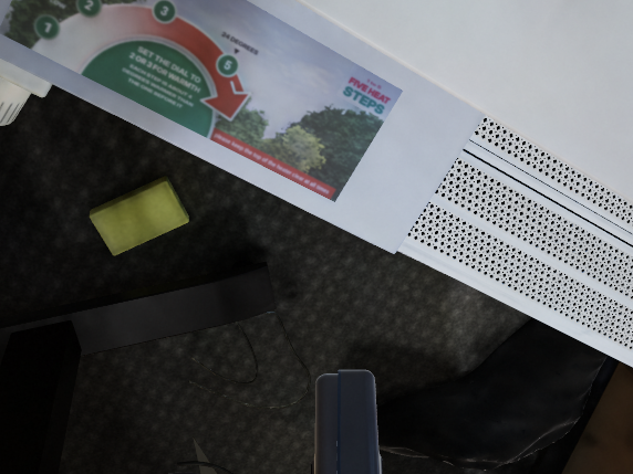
Which one is more in the foreground, the surface at (166, 119) or the surface at (45, 182)?
the surface at (166, 119)

Which lies at a shorter distance from the camera: the surface at (113, 427) or the surface at (211, 2)?
the surface at (211, 2)

Please tell me whether the surface at (342, 443) or the surface at (52, 128) is farther from the camera.
the surface at (52, 128)

I'm wondering how far the surface at (166, 119) is from the yellow sponge at (120, 225).
67.4 centimetres

How far is the yellow sponge at (120, 225) from me, looking through this camera?
109.2 centimetres

